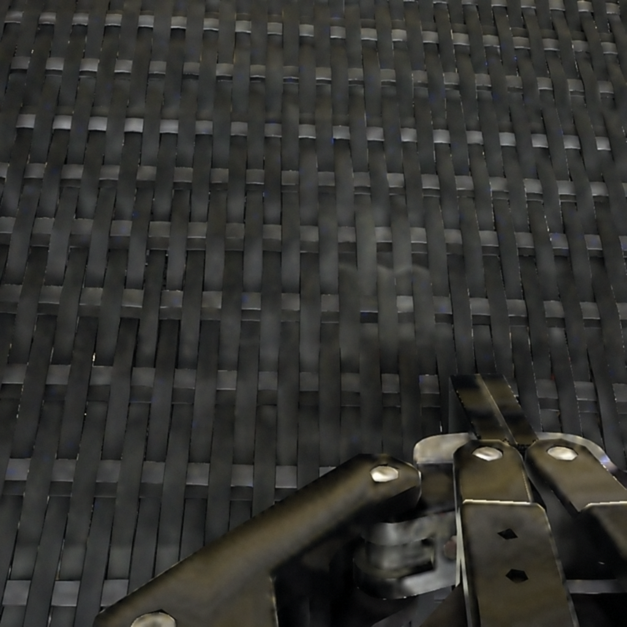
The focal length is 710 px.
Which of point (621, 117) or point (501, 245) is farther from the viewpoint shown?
point (621, 117)

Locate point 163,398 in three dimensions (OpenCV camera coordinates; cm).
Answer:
(-3.7, 2.1, 17.5)

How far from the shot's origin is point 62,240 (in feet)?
0.627

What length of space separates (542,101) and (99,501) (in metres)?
0.179

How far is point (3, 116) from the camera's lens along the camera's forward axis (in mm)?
208

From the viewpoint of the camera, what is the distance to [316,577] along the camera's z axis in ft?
0.341

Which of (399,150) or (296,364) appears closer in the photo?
(296,364)

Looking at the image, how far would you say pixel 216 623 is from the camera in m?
0.086

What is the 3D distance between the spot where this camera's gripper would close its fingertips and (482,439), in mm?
43

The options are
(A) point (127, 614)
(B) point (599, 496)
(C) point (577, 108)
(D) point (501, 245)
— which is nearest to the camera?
(A) point (127, 614)

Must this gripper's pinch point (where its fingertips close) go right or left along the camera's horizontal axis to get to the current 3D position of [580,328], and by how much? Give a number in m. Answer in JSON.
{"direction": "right", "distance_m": 0.034}

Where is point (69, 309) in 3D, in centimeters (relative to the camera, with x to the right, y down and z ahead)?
(-6.3, -0.1, 18.3)

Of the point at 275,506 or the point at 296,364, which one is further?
the point at 296,364

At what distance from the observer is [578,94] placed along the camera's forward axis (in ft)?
0.761

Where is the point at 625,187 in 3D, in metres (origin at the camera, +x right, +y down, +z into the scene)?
(0.095, -0.039, 0.217)

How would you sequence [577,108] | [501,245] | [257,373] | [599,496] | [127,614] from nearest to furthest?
1. [127,614]
2. [599,496]
3. [257,373]
4. [501,245]
5. [577,108]

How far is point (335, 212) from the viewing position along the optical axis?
203 millimetres

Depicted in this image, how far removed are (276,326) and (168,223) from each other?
4.3 cm

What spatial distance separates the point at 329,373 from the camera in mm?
182

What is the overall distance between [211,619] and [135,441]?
8.8 cm

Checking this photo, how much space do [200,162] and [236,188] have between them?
0.045 feet

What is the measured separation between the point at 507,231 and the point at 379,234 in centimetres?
3.8

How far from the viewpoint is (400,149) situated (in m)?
0.215

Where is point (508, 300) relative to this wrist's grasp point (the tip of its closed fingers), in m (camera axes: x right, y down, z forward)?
(0.015, -0.028, 0.026)

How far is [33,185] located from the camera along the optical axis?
0.655 feet

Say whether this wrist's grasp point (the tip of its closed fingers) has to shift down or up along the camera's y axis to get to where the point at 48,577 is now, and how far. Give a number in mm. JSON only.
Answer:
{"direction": "down", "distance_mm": 33}

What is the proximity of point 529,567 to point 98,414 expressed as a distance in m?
0.116
